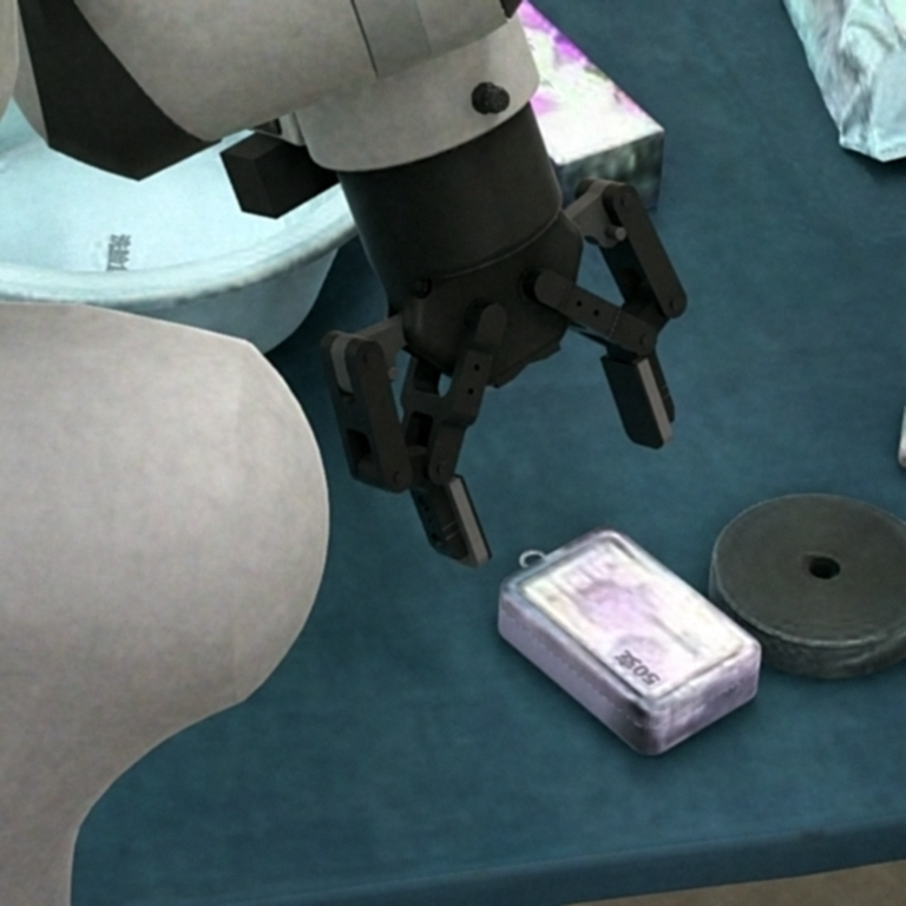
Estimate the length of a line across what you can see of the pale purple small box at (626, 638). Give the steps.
True size ≈ 6.5 cm
Opposite edges: (577, 700), (677, 576)
Size in the image = √((677 − 577)² + (700 − 576)²) = 159 px
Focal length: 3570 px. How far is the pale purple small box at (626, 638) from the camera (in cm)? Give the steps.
Distance from the camera = focal length × true size ÷ size in the image = 3570 × 6.5 ÷ 159 = 145.9 cm
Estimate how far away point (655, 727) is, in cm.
133.0
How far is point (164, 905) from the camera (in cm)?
128.1
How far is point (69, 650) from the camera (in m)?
0.869
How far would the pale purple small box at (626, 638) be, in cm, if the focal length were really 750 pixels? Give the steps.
Distance from the camera = focal length × true size ÷ size in the image = 750 × 6.5 ÷ 159 = 30.7 cm
